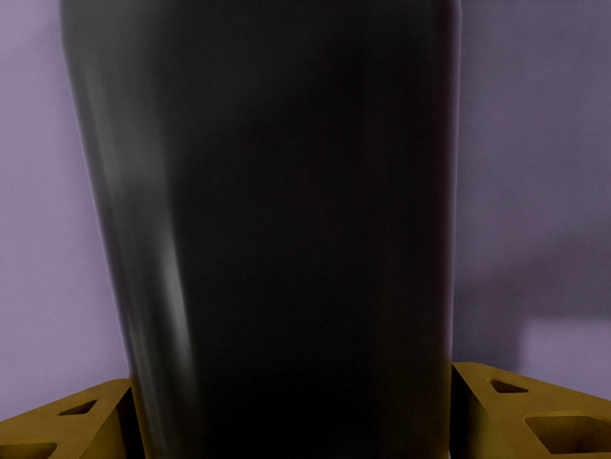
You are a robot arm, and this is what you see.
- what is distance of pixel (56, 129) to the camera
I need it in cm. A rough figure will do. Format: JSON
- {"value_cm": 9}
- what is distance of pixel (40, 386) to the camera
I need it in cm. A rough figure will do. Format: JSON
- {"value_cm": 11}
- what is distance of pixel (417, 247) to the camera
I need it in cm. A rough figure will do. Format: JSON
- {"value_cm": 6}
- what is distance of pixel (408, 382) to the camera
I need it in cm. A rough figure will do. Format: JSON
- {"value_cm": 7}
